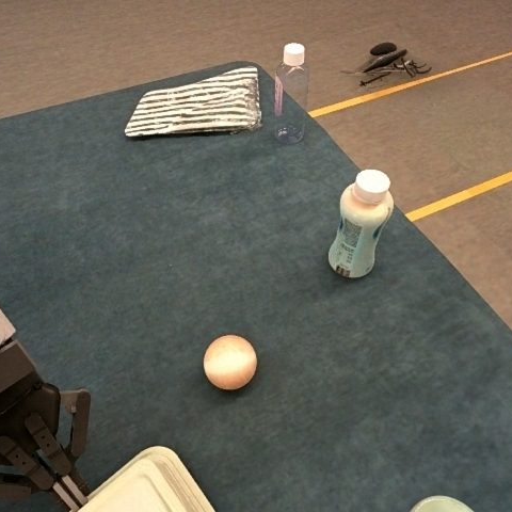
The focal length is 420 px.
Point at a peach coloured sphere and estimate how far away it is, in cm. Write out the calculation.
Position in the image: (222, 370)
Endpoints: (211, 381), (249, 343)
Span in pixels = sqrt((249 - 211)^2 + (381 - 343)^2) = 54 px
Physical span: about 6.1 cm
Distance from the camera = focal length * physical span / span in pixels = 420 * 6.1 / 54 = 47.4 cm
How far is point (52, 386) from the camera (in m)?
0.404
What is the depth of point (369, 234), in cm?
54.8
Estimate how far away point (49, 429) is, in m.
0.387
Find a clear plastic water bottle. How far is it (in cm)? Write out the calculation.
Position in the image: (291, 118)
Endpoints: (286, 142), (293, 66)
Span in pixels = sqrt((293 - 286)^2 + (142 - 66)^2) = 76 px
Physical span: about 14.4 cm
Distance from the camera = focal length * physical span / span in pixels = 420 * 14.4 / 76 = 79.6 cm
